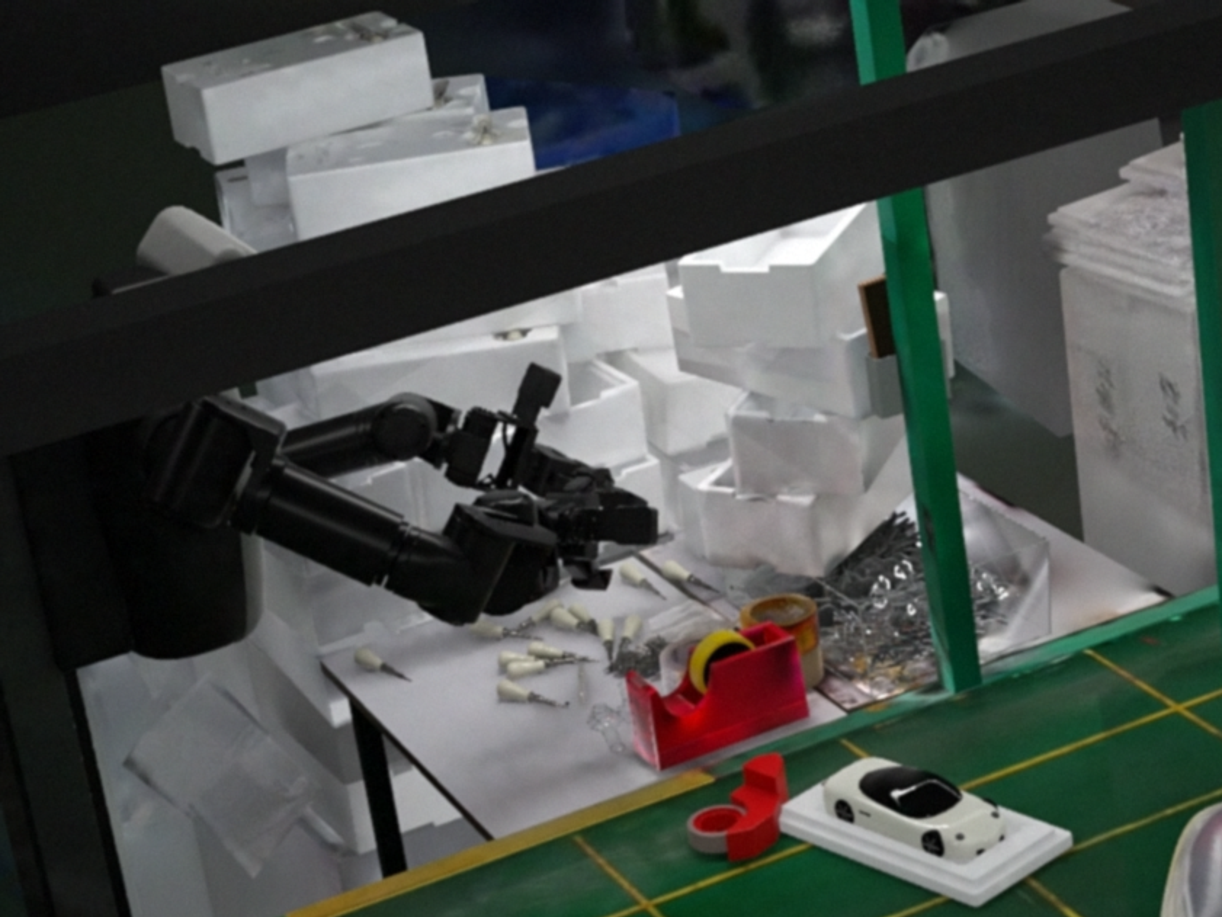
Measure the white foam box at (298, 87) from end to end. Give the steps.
Real size ≈ 36.0 cm
Edges: (171, 120), (425, 55)
Apparent size = √((425 − 171)² + (120 − 55)²) = 262 px
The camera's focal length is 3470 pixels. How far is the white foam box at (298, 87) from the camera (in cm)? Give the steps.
Depth = focal length × real size ÷ apparent size = 3470 × 36.0 ÷ 262 = 476.8 cm
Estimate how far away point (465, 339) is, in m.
4.563
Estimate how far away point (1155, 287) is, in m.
5.472
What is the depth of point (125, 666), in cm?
514.4
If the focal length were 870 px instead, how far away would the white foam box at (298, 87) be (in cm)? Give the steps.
Depth = focal length × real size ÷ apparent size = 870 × 36.0 ÷ 262 = 119.5 cm
